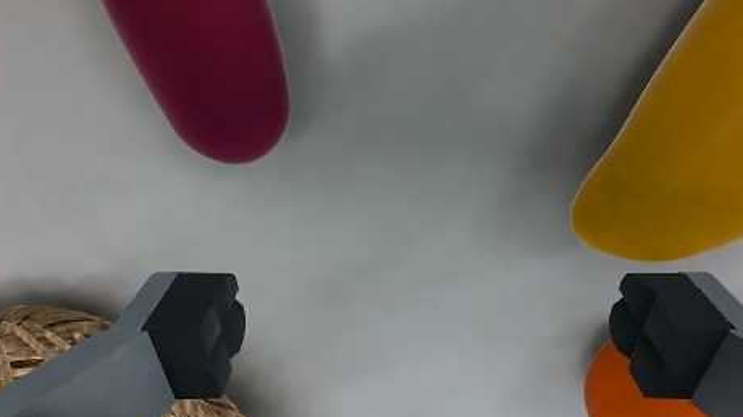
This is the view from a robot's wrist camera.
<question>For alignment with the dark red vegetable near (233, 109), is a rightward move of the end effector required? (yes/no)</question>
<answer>no</answer>
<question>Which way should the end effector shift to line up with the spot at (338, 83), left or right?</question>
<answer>left</answer>
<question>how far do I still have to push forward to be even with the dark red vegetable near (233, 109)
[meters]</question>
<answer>approx. 0.05 m</answer>
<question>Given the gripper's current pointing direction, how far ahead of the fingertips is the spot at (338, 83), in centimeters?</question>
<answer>approx. 9 cm</answer>
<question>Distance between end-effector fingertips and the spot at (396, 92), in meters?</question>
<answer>approx. 0.09 m</answer>
